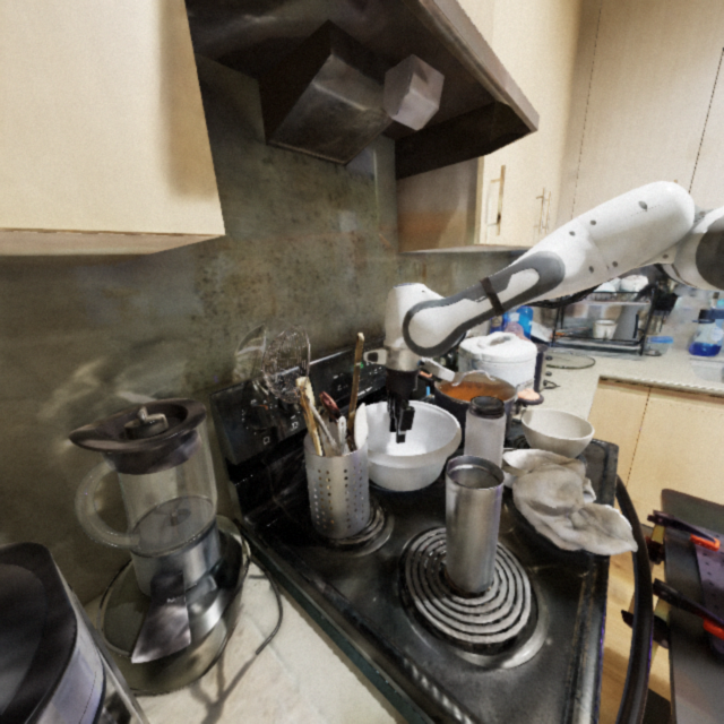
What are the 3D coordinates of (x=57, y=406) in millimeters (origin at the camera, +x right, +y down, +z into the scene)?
(-477, 70, 466)

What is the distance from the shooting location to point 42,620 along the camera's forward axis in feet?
0.702

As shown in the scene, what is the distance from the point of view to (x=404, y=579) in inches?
19.51

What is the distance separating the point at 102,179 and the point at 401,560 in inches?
25.38

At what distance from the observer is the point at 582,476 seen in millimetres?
626

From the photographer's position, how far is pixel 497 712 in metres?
0.343

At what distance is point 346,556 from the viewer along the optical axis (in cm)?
54.0

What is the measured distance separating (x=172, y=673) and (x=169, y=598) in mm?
87

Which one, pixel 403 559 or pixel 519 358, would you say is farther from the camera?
pixel 519 358

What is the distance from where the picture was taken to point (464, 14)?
0.374 meters

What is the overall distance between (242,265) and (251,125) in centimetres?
28.9

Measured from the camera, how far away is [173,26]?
276 millimetres

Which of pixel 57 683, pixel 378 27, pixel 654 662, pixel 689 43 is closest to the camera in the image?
pixel 57 683

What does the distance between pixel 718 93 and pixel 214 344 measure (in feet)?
6.912

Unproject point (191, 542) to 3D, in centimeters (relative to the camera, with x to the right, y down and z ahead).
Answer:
(-25.8, 27.3, 45.1)

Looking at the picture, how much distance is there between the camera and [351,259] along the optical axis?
90.7cm

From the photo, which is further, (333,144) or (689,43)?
(689,43)
